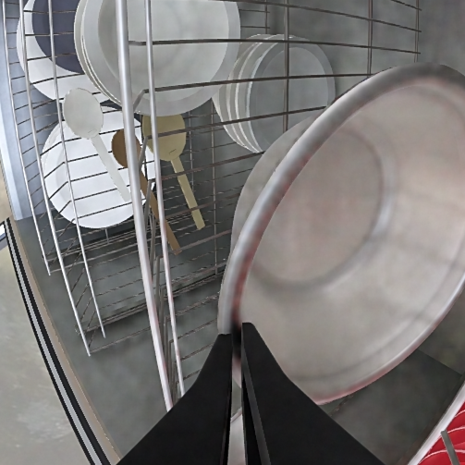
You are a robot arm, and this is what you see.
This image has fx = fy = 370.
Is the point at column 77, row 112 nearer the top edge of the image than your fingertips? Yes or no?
Yes.
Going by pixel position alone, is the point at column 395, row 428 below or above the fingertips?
Below.
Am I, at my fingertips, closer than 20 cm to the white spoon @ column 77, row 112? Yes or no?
No.
